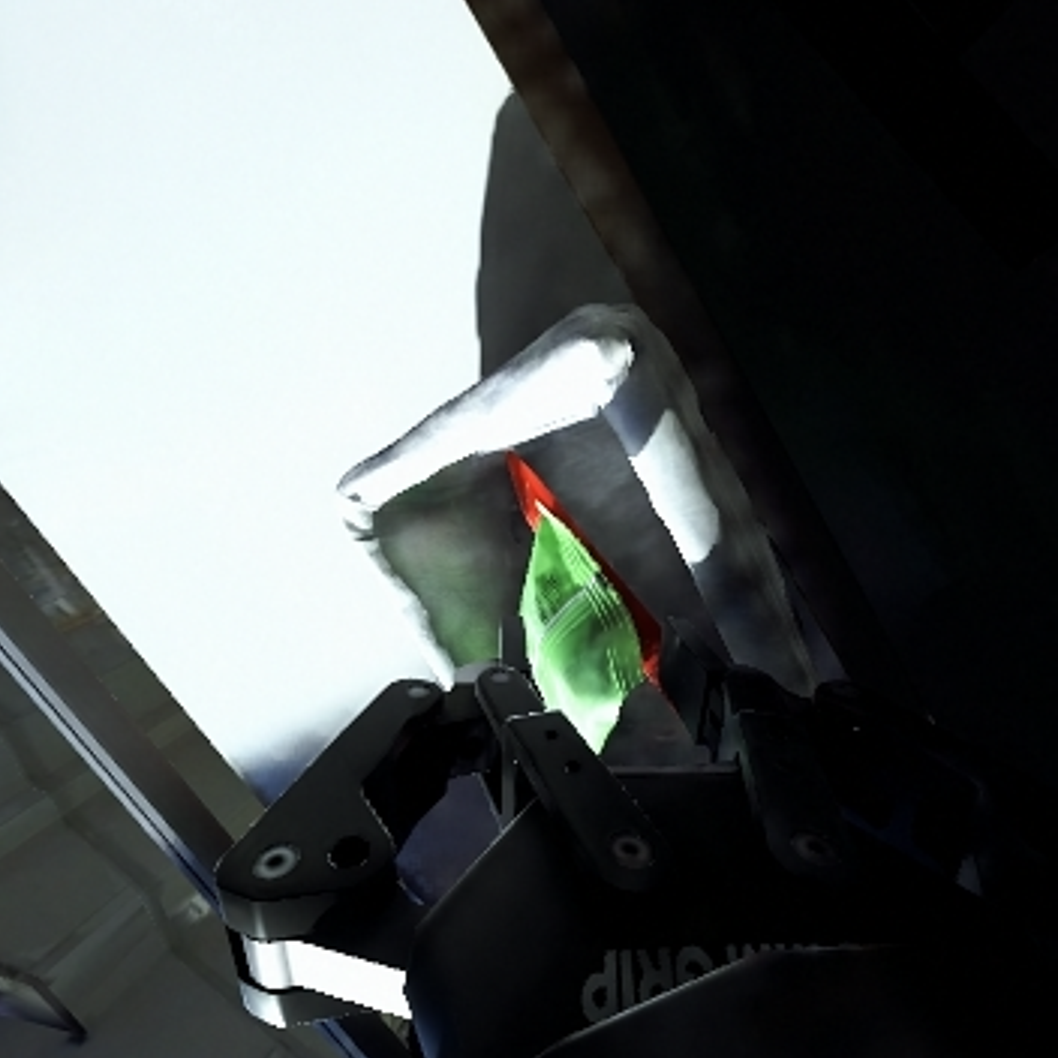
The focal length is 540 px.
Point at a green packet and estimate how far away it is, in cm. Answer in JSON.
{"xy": [572, 647], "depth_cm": 19.7}
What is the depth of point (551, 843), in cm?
8.2
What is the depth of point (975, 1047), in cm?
3.3
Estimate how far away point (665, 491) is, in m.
0.156
